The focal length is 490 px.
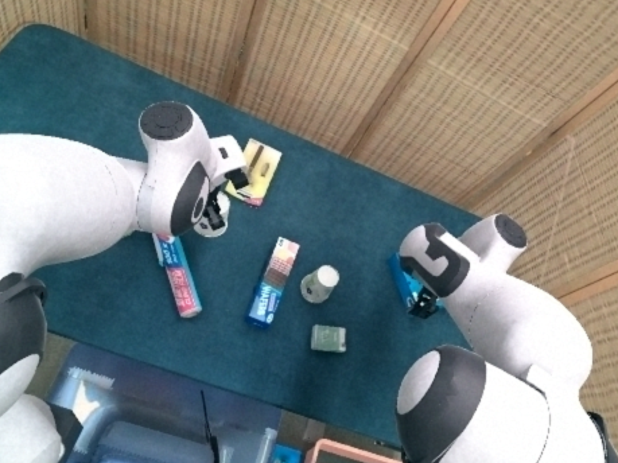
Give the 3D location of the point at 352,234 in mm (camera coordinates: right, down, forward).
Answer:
(115, 9, 1277)

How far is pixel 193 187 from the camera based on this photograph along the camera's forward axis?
2.207ft

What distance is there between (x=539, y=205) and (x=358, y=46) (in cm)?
75.5

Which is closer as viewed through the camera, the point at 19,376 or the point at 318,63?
the point at 19,376

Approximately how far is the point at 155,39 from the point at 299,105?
0.51m

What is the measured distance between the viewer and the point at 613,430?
1.20 m

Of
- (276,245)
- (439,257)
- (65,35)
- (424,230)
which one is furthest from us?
(65,35)

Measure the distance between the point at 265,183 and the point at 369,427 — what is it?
635 millimetres

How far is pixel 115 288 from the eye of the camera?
1.03 metres

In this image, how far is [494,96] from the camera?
1.46 m

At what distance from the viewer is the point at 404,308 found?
1231 mm

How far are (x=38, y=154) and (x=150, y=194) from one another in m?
0.29

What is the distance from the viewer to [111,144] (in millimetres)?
1166

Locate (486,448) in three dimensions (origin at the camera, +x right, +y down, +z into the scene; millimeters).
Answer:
(147, 179, 392)

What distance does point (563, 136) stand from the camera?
145.3 centimetres

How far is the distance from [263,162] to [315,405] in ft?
2.03

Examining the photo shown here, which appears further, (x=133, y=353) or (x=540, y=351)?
(x=133, y=353)

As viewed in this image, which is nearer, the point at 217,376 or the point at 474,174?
the point at 217,376

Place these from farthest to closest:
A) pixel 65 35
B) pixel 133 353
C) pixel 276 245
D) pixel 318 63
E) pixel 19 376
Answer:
pixel 318 63
pixel 65 35
pixel 276 245
pixel 133 353
pixel 19 376

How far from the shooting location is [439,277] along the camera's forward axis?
2.084 ft

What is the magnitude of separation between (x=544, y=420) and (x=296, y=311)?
764 mm

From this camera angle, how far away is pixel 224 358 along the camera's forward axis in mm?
1034

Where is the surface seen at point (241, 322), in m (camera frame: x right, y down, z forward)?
(-0.148, 0.201, 1.080)
